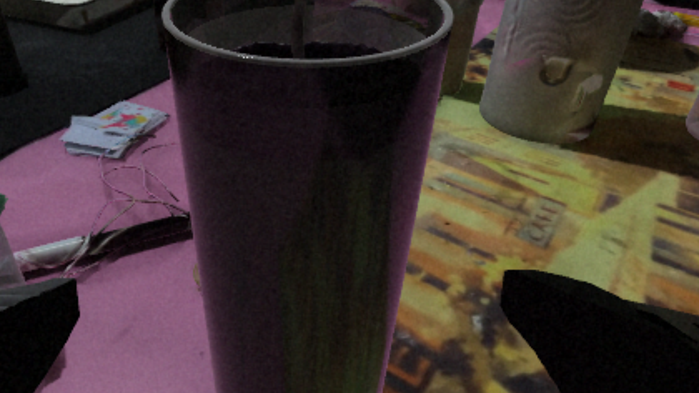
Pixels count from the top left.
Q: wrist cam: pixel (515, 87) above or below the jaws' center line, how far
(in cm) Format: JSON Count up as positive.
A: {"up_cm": 2.4}
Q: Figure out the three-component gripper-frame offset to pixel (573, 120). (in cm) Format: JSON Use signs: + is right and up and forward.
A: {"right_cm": 17.3, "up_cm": 0.5, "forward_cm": 22.8}
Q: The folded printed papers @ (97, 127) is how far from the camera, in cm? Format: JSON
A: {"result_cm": 33.1}
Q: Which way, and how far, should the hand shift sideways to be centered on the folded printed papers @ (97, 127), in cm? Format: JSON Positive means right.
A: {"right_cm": -12.1}
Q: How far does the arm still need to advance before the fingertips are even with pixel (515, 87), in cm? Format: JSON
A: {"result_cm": 23.5}
